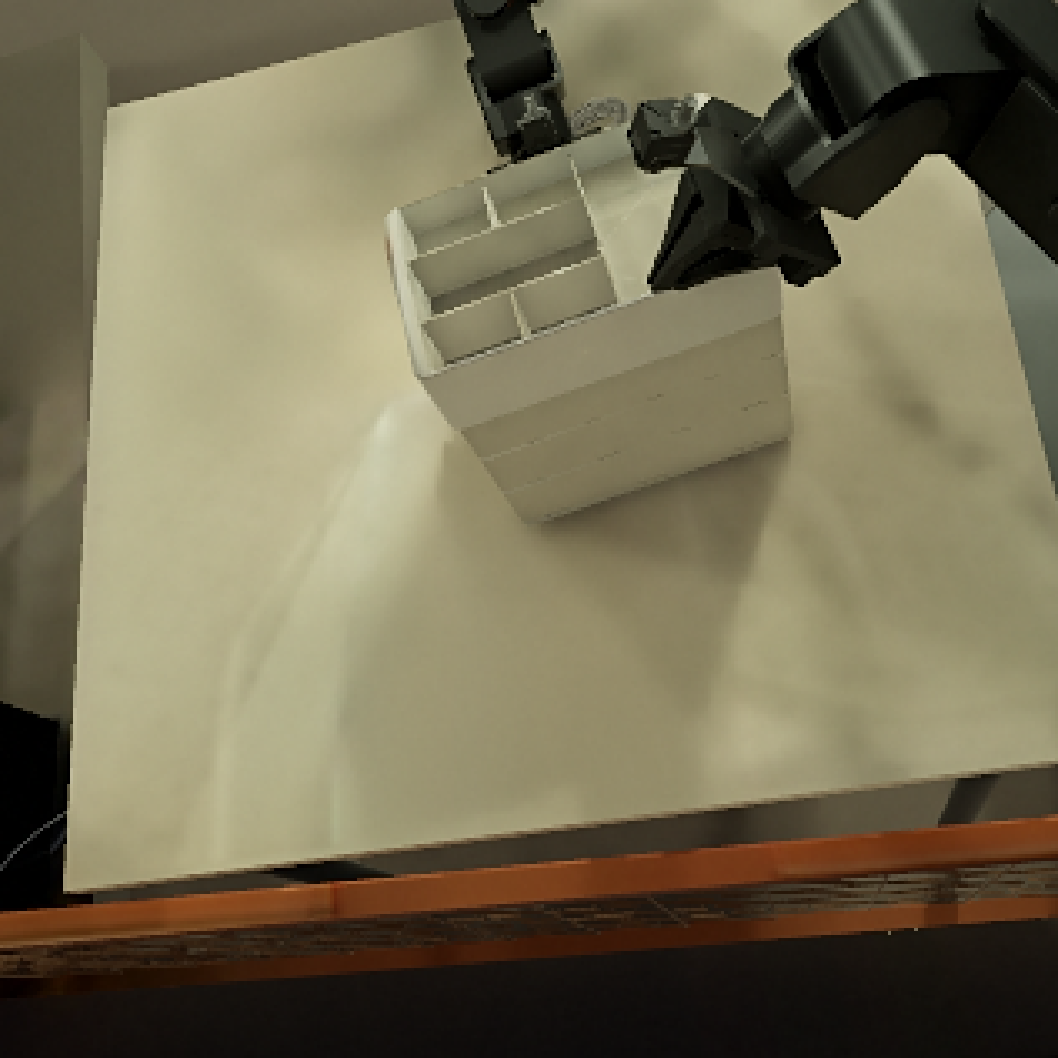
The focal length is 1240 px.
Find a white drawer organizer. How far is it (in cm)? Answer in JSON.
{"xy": [605, 405], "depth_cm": 86.4}
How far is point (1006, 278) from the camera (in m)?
1.52
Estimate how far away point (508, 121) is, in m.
1.03
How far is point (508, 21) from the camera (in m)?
1.02
